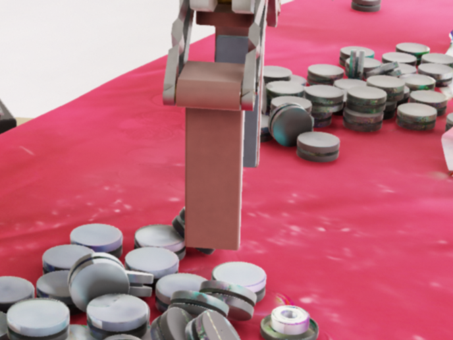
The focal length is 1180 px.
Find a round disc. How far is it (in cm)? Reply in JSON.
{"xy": [289, 318], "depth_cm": 66.9}
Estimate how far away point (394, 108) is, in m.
1.004
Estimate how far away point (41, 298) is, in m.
0.647
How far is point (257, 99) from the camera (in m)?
0.519
